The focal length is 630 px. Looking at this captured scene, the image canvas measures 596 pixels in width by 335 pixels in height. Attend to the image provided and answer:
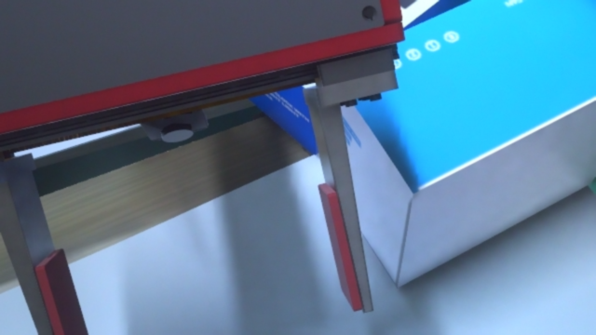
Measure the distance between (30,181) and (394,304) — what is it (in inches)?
9.62

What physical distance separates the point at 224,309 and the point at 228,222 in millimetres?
60

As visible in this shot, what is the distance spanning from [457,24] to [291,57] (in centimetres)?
18.1

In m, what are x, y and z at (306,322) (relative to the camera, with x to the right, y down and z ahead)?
(0.005, 0.095, 0.385)

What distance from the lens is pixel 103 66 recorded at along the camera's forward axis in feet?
0.601

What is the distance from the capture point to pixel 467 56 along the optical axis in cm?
32.9

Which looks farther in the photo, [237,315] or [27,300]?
[237,315]

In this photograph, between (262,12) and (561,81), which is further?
(561,81)

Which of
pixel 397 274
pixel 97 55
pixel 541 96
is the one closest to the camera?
pixel 97 55

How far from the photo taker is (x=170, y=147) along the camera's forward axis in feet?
1.908

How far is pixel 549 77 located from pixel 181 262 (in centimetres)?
25.0

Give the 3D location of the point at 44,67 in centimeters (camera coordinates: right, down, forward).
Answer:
(-7.3, -2.9, 18.1)

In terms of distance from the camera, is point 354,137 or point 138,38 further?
point 354,137

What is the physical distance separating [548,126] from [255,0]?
0.595 ft

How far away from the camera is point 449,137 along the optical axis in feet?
0.993

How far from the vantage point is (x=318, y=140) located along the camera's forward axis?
21.7 centimetres

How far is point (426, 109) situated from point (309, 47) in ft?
0.452

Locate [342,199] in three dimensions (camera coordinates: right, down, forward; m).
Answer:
(0.014, 0.011, 0.205)

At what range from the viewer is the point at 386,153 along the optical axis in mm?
301

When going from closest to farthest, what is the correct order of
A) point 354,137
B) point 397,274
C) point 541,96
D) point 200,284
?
point 541,96 → point 354,137 → point 397,274 → point 200,284

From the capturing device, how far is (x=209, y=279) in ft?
1.326

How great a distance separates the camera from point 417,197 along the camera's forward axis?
0.961 ft

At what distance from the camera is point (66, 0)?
0.590ft
